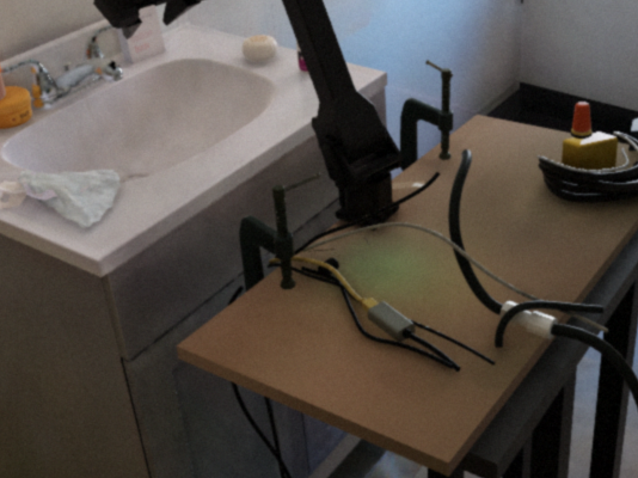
The distance between the camera and the chrome faucet @ (79, 81) comes out to 58.7 inches.
A string stretched from the spot at (442, 283) to the spot at (455, 210) would measure 4.2 inches.
Relative to the camera, the spot at (618, 274) sits at a depth of 44.5 inches.
